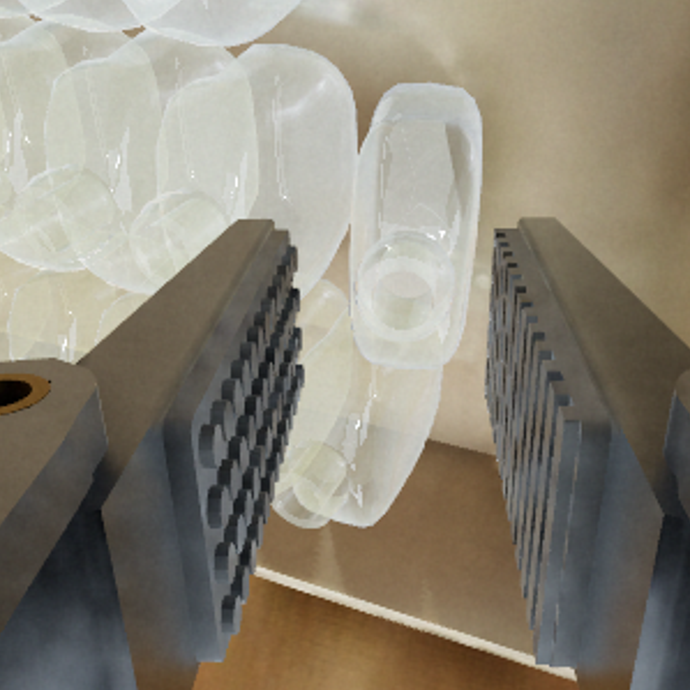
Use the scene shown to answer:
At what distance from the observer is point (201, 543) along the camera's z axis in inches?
2.33

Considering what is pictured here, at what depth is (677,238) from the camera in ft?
0.441

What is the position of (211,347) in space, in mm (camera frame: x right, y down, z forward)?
(-11, 1, 69)

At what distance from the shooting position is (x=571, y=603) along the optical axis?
5.9cm

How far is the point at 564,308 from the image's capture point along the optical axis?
0.073 meters

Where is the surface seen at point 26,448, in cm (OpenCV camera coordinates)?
(-1.6, 0.5, 4.1)

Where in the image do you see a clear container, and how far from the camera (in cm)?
(409, 268), 10.4 cm

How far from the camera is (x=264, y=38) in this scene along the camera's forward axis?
0.489 ft

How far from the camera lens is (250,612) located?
154 millimetres

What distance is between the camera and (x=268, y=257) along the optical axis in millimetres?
93

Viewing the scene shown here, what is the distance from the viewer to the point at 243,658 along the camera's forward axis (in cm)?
14.5
